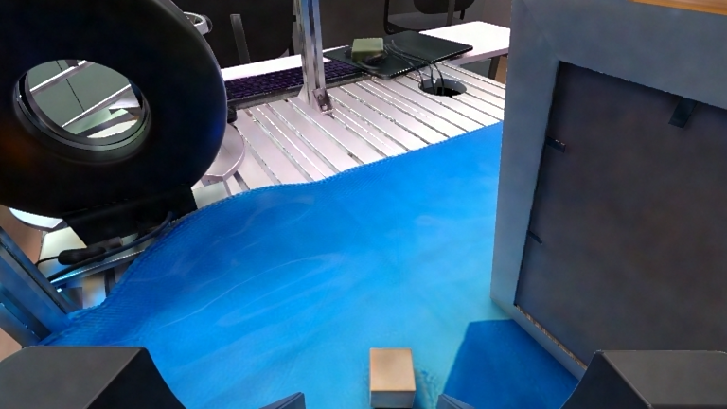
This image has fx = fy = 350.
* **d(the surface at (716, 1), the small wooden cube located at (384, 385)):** 24 centimeters
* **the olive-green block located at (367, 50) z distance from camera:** 80 centimeters
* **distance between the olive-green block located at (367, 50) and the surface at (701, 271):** 77 centimeters
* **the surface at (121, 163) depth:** 34 centimeters
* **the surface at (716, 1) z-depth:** 9 centimeters
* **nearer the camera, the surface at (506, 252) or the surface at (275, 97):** The surface at (506, 252)
